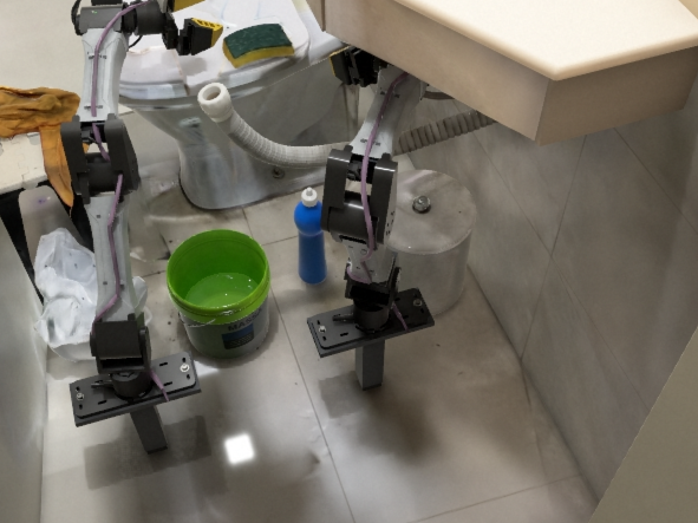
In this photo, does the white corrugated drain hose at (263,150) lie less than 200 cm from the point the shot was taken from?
yep

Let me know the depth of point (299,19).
Looks like 169 cm.

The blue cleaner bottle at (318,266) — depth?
177 cm.

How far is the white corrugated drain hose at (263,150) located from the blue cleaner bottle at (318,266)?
I'd say 42 cm.

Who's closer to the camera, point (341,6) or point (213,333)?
Point (341,6) is nearer the lens.

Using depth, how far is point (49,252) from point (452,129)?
My estimate is 81 cm.

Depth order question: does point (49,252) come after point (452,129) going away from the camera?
yep

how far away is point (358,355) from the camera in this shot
Approximately 160 cm.

